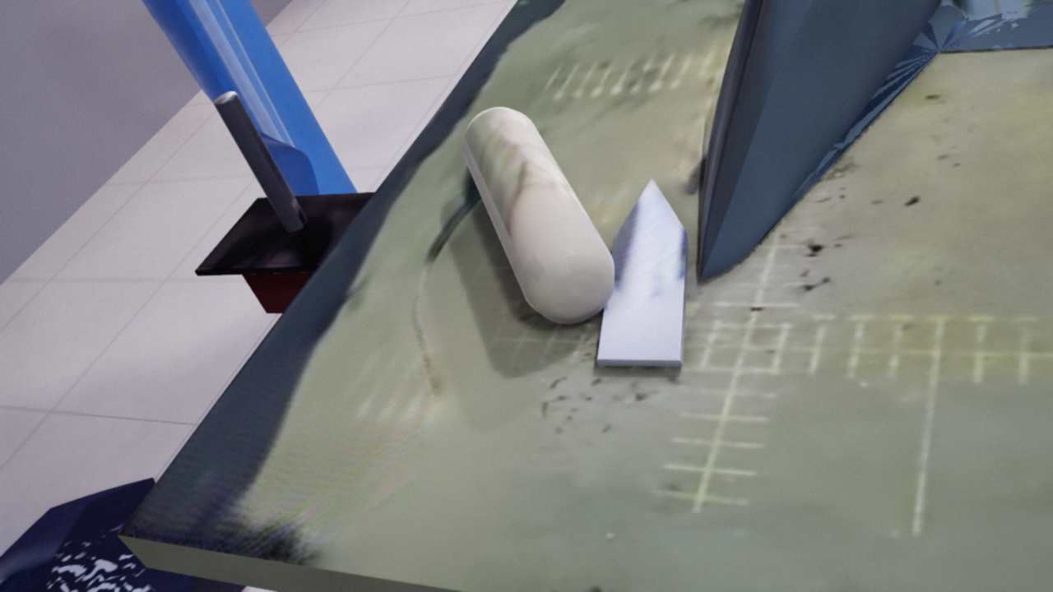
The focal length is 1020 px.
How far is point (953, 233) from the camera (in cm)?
35.1
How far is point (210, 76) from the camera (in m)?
1.241
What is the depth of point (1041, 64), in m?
0.408
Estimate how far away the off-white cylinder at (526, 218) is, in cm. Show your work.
Real size ≈ 3.4 cm
Edges: (497, 231), (576, 197)
Size in pixels = √((576 - 497)² + (231 - 197)²) = 86 px
Distance = focal length · real size / size in pixels = 1020 · 3.4 / 86 = 40.3 cm
